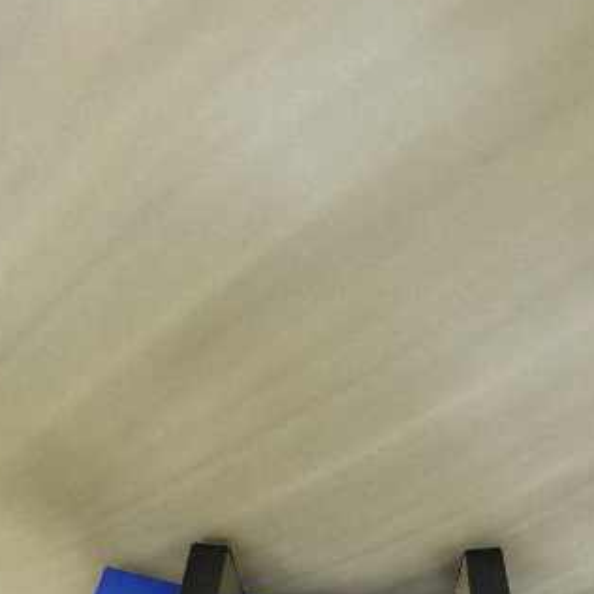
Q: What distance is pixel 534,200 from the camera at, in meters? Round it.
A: It's about 0.06 m away.
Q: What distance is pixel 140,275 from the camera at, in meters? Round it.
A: It's about 0.07 m away.
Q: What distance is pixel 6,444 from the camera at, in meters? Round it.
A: It's about 0.10 m away.
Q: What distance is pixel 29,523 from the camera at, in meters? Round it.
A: It's about 0.11 m away.
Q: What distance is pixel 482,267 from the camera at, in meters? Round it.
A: It's about 0.07 m away.
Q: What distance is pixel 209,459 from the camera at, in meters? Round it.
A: It's about 0.09 m away.
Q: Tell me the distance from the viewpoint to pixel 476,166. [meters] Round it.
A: Roughly 0.06 m from the viewpoint.
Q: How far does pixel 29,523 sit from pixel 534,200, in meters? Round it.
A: That's roughly 0.12 m.
